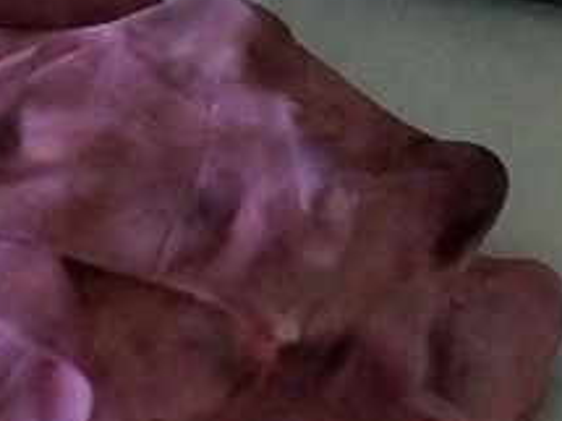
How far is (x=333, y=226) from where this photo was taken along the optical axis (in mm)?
292

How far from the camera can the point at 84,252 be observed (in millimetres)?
274

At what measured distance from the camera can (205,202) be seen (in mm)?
300

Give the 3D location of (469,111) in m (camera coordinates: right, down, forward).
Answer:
(0.063, -0.033, 0.432)

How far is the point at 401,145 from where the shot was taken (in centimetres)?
31.9

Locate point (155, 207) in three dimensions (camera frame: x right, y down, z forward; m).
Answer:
(-0.028, -0.001, 0.291)

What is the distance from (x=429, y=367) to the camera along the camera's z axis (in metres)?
0.326

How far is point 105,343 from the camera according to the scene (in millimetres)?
257

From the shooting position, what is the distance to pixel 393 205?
300 millimetres

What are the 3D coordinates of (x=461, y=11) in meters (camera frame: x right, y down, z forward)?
(0.063, -0.070, 0.454)

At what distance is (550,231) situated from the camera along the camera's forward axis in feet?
1.350

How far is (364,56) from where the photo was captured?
1.442 ft
